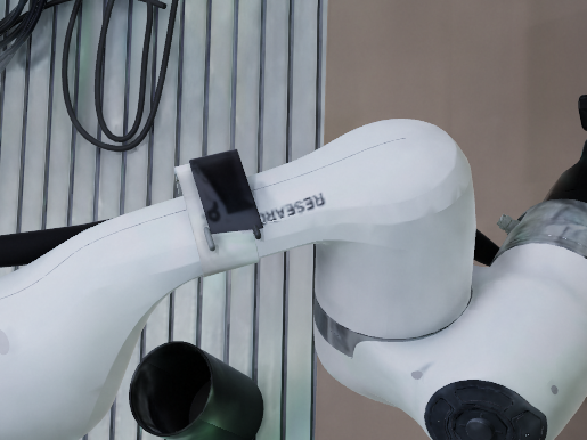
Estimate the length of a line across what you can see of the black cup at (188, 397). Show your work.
Real size ≈ 12.7 cm
Edges: (134, 370), (257, 431)
Size in pixels = √((257 - 134)² + (431 - 370)²) = 137 px
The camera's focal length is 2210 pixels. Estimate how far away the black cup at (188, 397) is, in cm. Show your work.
Depth = focal length · real size / size in pixels = 2210 · 12.7 / 137 = 204.9 cm
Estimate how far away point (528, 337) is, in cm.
128.7
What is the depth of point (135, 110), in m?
2.182
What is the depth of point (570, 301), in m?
1.314
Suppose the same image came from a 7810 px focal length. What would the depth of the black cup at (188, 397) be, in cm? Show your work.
Depth = focal length · real size / size in pixels = 7810 · 12.7 / 137 = 724.0 cm
